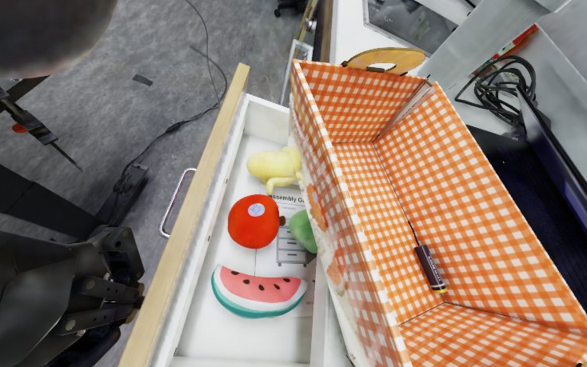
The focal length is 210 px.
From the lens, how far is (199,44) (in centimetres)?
149.2

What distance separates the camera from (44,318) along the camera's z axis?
0.116m

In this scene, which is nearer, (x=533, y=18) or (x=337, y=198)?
(x=337, y=198)

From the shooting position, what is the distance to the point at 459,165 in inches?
8.77

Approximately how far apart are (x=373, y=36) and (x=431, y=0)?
0.521 m

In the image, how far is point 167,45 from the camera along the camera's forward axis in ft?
4.558

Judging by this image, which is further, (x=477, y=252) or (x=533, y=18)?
(x=533, y=18)

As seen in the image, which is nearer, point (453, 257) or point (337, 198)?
point (337, 198)

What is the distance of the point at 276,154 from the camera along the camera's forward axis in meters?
0.366

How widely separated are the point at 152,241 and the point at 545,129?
1.188 m

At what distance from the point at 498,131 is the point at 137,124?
144.7 cm

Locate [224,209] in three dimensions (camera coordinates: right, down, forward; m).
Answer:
(-0.119, 0.045, 0.360)

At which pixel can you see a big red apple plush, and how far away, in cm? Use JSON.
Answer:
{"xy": [260, 211], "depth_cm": 30.0}

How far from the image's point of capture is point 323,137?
0.146 meters

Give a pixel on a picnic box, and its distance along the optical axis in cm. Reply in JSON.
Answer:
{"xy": [386, 147], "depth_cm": 29.0}

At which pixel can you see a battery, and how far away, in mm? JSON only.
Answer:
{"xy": [422, 257], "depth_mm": 240}

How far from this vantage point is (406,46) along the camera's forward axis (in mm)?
498

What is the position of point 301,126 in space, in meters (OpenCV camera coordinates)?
(0.006, -0.049, 0.179)

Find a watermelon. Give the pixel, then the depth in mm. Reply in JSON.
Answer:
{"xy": [251, 296], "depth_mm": 267}

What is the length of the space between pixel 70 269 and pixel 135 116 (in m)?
1.281

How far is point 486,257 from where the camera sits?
0.206 m
